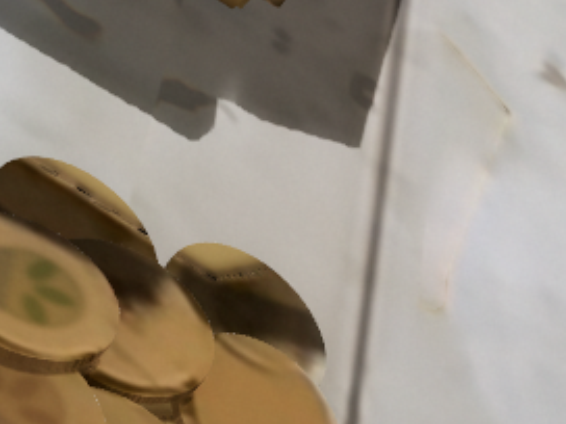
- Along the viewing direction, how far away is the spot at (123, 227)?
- 64.8 cm.
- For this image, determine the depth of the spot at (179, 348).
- 61.5 cm.
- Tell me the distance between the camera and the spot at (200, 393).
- 61.4 cm.
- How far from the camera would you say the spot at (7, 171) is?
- 63.3 cm.
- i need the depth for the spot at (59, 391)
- 57.7 cm.
